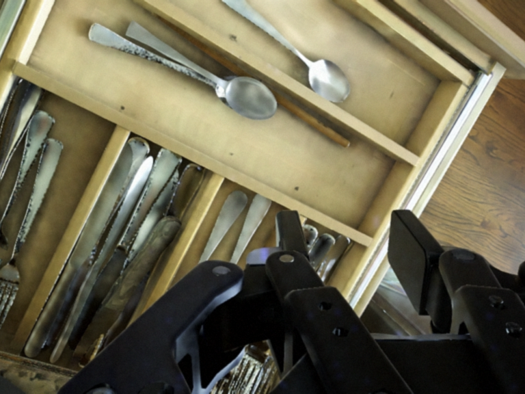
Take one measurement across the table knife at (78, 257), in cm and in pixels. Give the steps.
Actual size: about 22.3 cm
Endpoints: (30, 356), (131, 149)
Size in the image = sqrt((131 - 30)^2 + (356 - 149)^2) = 230 px
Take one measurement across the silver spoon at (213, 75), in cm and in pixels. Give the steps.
Actual size: about 14.7 cm
Endpoints: (129, 25), (274, 112)
Size in the image = sqrt((274 - 129)^2 + (112 - 25)^2) = 169 px
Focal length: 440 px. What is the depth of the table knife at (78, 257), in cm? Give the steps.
Distance from the camera = focal length * actual size / size in the image = 440 * 22.3 / 230 = 42.7 cm
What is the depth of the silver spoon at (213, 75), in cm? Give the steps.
Distance from the camera = focal length * actual size / size in the image = 440 * 14.7 / 169 = 38.3 cm
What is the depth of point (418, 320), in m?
0.56
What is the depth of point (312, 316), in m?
0.09
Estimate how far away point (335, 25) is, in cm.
42.9
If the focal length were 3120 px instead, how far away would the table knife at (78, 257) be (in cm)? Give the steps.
Distance from the camera = focal length * actual size / size in the image = 3120 * 22.3 / 230 = 302.5 cm
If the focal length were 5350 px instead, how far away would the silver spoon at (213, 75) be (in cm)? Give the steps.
Distance from the camera = focal length * actual size / size in the image = 5350 * 14.7 / 169 = 465.4 cm
